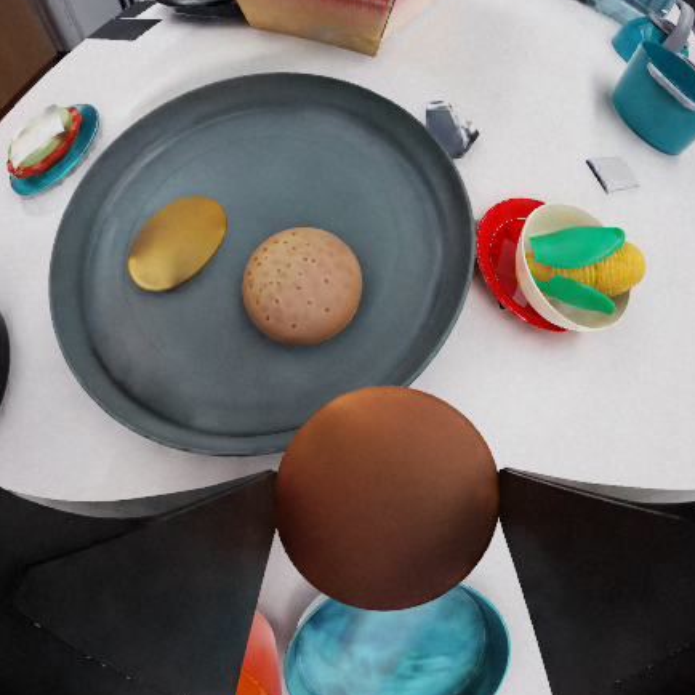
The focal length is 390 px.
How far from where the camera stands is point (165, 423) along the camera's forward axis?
0.18 m

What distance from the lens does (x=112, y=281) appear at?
0.21 metres

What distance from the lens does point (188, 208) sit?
0.733 feet

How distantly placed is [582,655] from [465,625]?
0.514ft

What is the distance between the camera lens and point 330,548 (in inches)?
3.92

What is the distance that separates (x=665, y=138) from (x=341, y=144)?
328 mm

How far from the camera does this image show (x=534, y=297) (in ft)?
0.62

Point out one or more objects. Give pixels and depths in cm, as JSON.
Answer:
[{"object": "toy burger top bun", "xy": [308, 308], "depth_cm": 19.0}, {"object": "toy food slice", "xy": [151, 255], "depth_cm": 21.2}, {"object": "teal pot", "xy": [671, 122], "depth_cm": 23.4}, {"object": "grey plate", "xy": [197, 378], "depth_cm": 19.8}]

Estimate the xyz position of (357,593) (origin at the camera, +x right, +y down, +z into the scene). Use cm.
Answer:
(0.2, 7.0, 9.5)

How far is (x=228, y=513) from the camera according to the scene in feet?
0.23

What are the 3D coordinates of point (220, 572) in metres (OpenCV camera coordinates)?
(-0.025, 0.044, 0.065)

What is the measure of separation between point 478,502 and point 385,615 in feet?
0.40

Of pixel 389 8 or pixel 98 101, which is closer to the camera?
pixel 389 8

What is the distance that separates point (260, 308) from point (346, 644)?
18.6 cm

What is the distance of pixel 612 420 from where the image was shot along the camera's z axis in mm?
206

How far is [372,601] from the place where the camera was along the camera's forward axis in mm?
94

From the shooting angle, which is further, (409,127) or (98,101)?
(98,101)

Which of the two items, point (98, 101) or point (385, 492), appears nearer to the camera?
point (385, 492)
